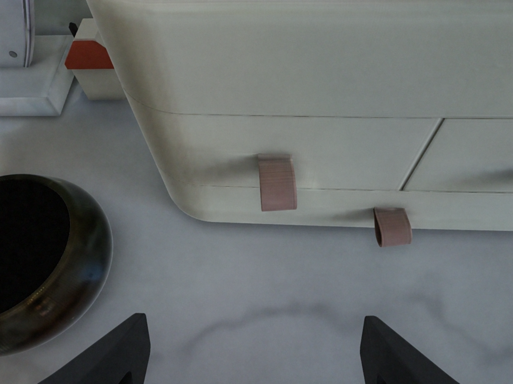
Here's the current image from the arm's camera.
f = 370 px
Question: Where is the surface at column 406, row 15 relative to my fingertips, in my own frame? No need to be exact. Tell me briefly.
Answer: Should be 4 cm right, 8 cm up and 4 cm forward.

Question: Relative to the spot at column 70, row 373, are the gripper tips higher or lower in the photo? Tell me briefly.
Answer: The gripper tips are higher in the photo.

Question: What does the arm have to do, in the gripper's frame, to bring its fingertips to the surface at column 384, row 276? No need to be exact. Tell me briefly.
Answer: Go 7 cm right, 5 cm down and 10 cm forward.

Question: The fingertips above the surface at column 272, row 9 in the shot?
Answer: No.

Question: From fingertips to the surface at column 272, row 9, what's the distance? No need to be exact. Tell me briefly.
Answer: 9 cm in a straight line.

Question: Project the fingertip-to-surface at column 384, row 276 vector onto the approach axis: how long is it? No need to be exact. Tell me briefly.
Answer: 10 cm more.

